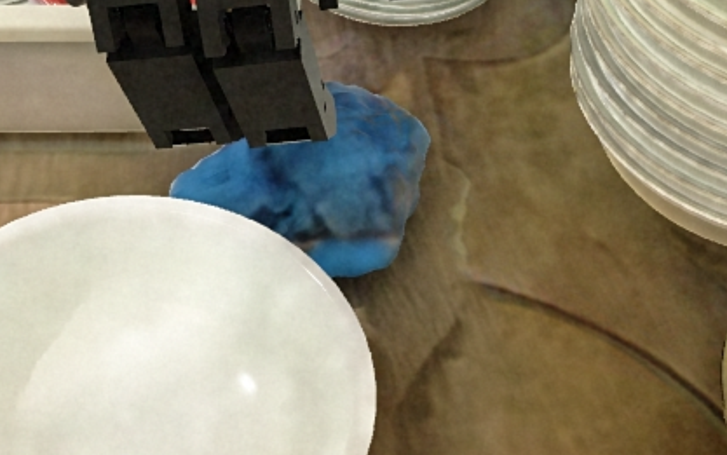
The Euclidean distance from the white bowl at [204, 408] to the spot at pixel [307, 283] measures 6cm.
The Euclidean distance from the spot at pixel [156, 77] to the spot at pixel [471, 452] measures 21cm.
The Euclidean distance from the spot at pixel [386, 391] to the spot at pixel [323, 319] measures 6cm.
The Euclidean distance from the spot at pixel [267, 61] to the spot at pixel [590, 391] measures 24cm.
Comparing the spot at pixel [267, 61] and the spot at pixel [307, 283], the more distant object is the spot at pixel [307, 283].
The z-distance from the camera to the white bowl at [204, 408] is 48cm.
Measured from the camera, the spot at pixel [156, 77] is 36cm away.
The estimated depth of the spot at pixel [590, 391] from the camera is 52cm.
